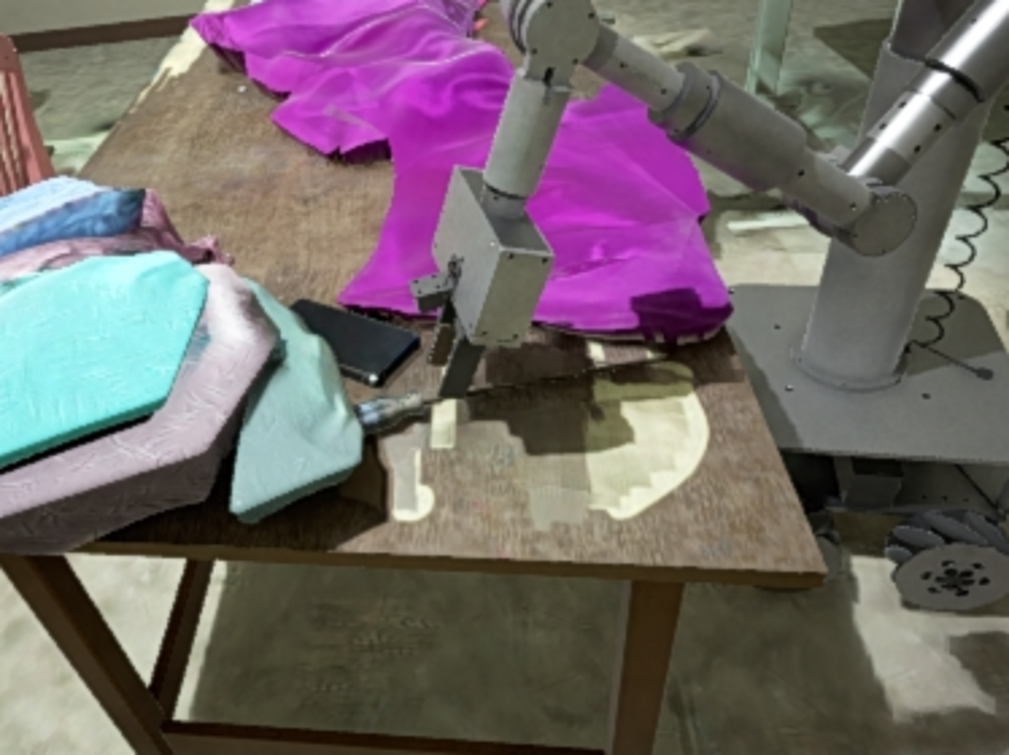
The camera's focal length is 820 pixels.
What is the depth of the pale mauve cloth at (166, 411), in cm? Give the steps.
Physical size ≈ 27.7 cm
Endpoints: (6, 552), (272, 320)
Size in the image = sqrt((272 - 6)^2 + (552 - 320)^2) = 353 px
Distance = focal length * physical size / size in the image = 820 * 27.7 / 353 = 64.3 cm
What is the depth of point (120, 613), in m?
1.629
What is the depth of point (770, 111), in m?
0.639
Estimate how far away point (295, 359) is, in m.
0.696
